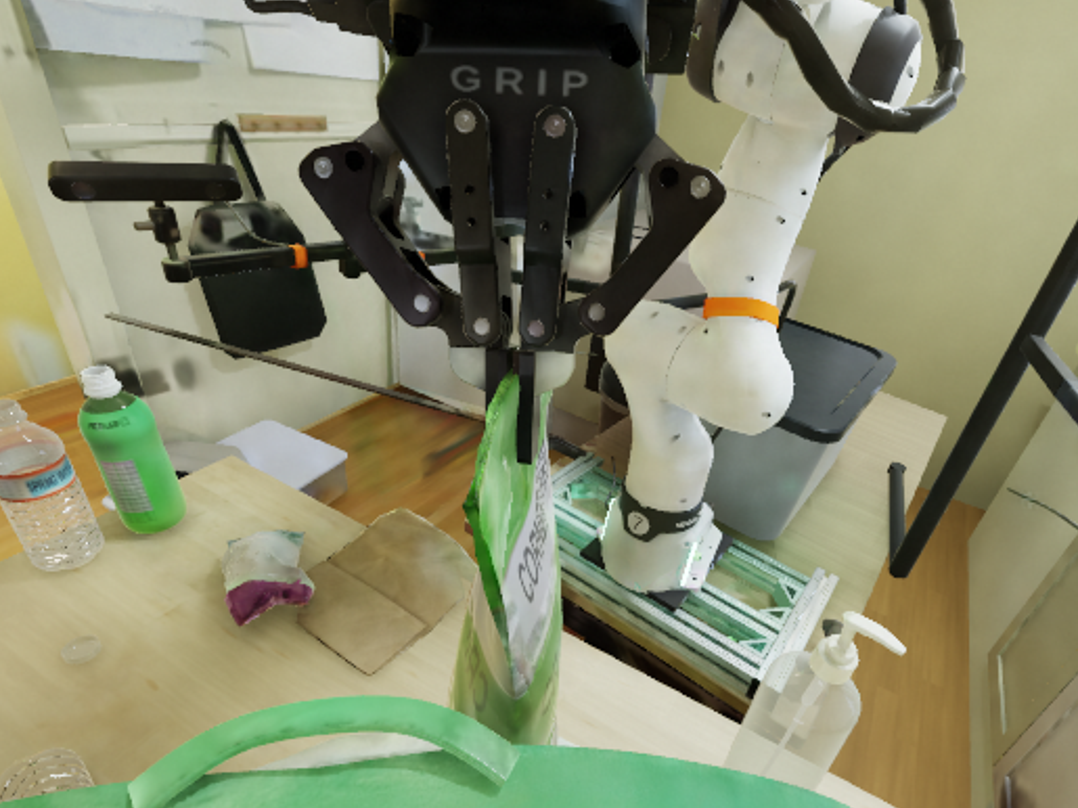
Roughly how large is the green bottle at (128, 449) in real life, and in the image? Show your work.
Real span ~ 20.3 cm
Edge pixels: (91, 366), (165, 530)
Span in pixels = sqrt((165 - 91)**2 + (530 - 366)**2) = 180 px
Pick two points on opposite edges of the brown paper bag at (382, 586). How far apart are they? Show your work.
Real span ~ 20.7 cm
Edge pixels: (324, 645), (440, 529)
Span in pixels = sqrt((440 - 324)**2 + (645 - 529)**2) = 164 px
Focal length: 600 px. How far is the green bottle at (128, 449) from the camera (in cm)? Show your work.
Distance = focal length * real span / span in pixels = 600 * 20.3 / 180 = 67.7 cm
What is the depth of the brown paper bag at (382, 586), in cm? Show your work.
Distance = focal length * real span / span in pixels = 600 * 20.7 / 164 = 75.7 cm
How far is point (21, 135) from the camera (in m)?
1.393
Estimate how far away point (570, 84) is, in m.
0.174
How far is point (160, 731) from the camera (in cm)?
54.1
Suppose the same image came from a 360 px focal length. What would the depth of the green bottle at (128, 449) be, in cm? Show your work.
Distance = focal length * real span / span in pixels = 360 * 20.3 / 180 = 40.6 cm
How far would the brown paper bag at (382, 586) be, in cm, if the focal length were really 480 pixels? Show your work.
Distance = focal length * real span / span in pixels = 480 * 20.7 / 164 = 60.6 cm
